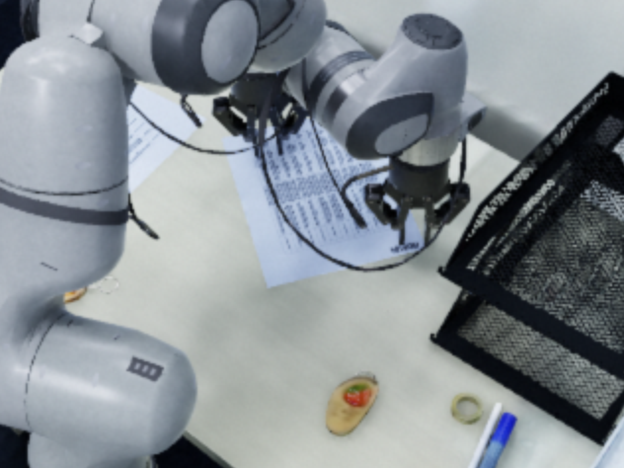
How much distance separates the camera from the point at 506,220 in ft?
4.774

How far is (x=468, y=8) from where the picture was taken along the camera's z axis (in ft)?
7.965

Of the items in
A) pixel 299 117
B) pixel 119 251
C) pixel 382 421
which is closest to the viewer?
pixel 119 251

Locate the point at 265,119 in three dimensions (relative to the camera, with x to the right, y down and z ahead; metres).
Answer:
(-0.051, -0.125, 1.339)

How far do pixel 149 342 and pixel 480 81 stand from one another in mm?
1375

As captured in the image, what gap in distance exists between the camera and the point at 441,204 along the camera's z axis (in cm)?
157.8

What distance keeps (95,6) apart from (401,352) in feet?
2.222

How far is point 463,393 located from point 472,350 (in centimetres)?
6.3

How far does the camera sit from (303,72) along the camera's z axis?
4.349 feet

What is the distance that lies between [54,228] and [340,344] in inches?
23.91

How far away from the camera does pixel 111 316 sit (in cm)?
156.3

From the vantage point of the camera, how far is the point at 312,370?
4.904ft

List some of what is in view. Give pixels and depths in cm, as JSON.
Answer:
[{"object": "flat tan oval disc", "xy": [362, 393], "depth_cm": 145.7}]

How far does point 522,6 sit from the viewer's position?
7.953ft

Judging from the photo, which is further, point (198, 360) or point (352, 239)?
point (352, 239)

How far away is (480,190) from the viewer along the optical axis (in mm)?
1665

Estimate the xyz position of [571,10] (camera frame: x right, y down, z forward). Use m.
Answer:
(0.516, -0.444, 2.409)

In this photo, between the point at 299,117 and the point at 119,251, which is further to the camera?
the point at 299,117
